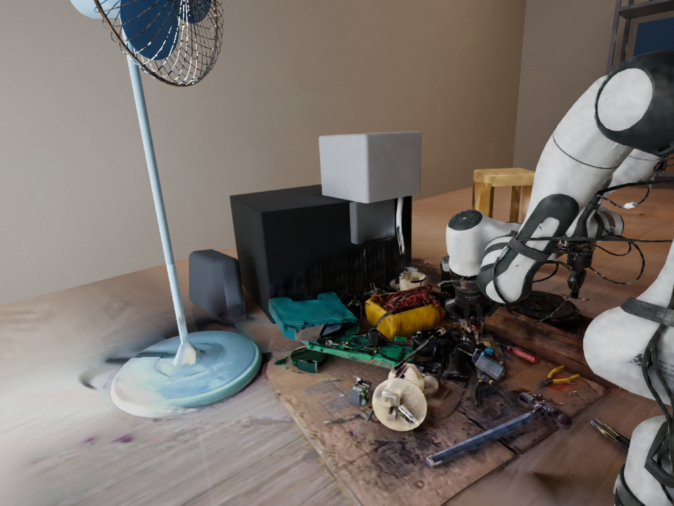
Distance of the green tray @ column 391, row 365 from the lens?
From the lens, the green tray @ column 391, row 365 is about 98.4 centimetres away.
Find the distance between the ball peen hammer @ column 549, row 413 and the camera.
The depth of the ball peen hammer @ column 549, row 413 is 85.0 centimetres.
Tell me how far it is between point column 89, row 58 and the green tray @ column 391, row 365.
Going straight from point column 89, row 58 to the green tray @ column 391, row 365 covers 188.1 centimetres.
